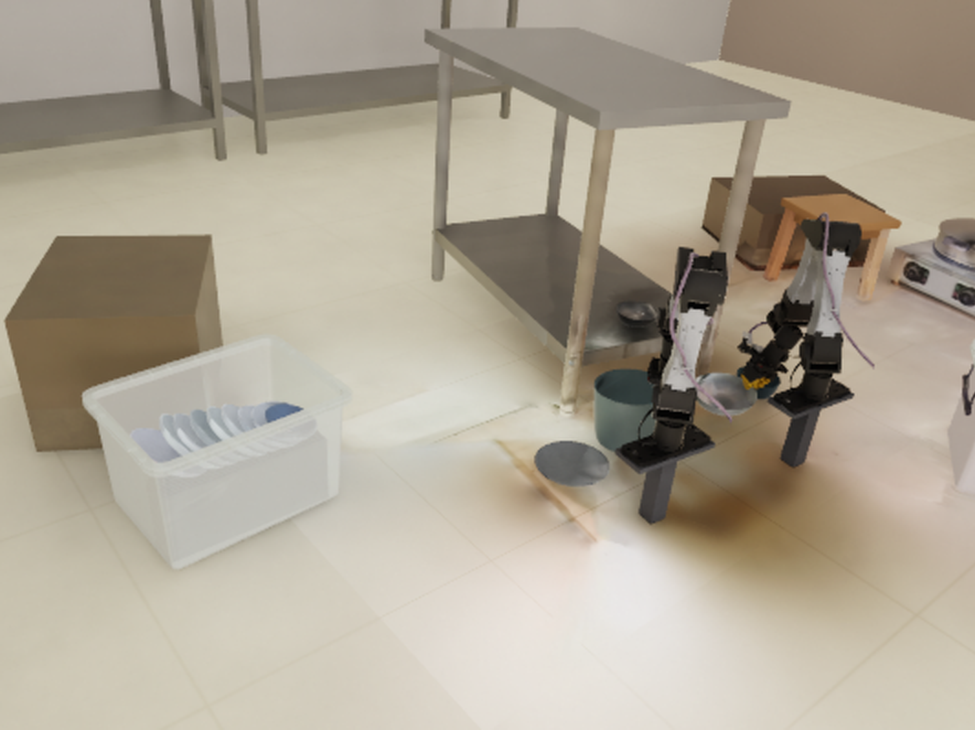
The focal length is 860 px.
Question: Wider than 0.4m? I mean the flat dark-grey disc at [575, 463]. Answer in JSON.
Answer: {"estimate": false}

